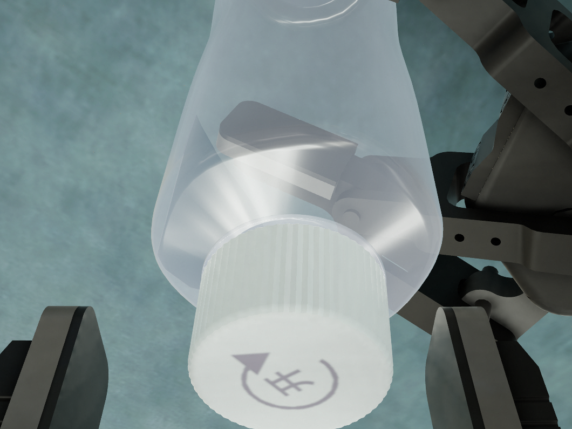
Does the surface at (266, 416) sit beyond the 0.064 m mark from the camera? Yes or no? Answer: Yes.
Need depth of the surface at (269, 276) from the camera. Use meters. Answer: 0.102 m.
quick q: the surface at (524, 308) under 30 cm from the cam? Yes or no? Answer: Yes.
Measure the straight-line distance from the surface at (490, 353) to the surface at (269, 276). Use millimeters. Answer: 35 mm.
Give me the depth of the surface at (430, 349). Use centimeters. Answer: 12.1 cm.
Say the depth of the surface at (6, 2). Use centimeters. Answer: 25.4 cm.
